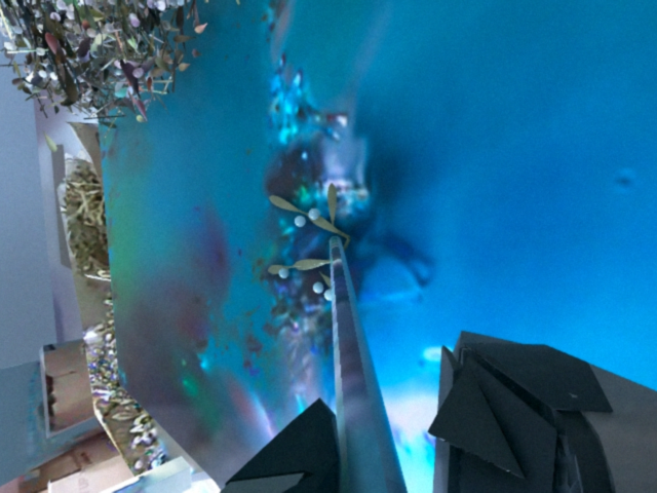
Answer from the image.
Tell me how far it is between the surface at (295,337) and the surface at (429,304). [millimeters]
Answer: 177 millimeters
Depth difference? the surface at (468,211) vs. the surface at (570,164). [millimeters]
Answer: 47 millimeters
The surface at (606,121) nearer to the lens than the surface at (395,8)? Yes or no?
Answer: Yes
What depth would a depth sensor at the camera report for the surface at (429,304), in millimeters?
Answer: 277 millimeters
What's the distance to the surface at (643,410) from the camera position, in millimeters?
Answer: 38 millimeters
